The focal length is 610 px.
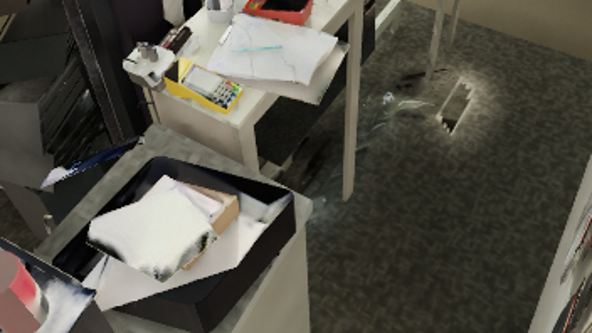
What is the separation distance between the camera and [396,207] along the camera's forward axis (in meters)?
2.77

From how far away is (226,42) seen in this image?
167.4 cm

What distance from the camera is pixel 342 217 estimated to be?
2.74 m

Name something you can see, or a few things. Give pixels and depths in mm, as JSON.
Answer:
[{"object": "white papers", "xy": [258, 64], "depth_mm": 1621}, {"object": "white package", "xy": [185, 214], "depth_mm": 1247}]

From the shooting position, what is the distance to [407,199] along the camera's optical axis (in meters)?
2.79

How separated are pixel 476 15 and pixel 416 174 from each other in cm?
126.1

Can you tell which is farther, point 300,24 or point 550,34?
point 550,34

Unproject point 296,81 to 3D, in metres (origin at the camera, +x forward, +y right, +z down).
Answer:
(1.569, 0.002, -0.221)

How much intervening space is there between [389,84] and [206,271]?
2204 millimetres

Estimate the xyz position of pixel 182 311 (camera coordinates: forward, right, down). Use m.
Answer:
(1.248, -0.229, 0.292)

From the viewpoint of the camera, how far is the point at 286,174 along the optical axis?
2903 mm

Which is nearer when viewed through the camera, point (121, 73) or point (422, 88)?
point (121, 73)

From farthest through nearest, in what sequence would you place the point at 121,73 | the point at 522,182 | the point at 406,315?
the point at 522,182
the point at 406,315
the point at 121,73

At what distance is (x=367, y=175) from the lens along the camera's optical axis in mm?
2880

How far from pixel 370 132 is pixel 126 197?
185.2 centimetres

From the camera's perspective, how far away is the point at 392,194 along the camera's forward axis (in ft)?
9.22

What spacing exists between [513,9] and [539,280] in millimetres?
1782

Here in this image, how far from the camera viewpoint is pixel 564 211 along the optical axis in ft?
8.94
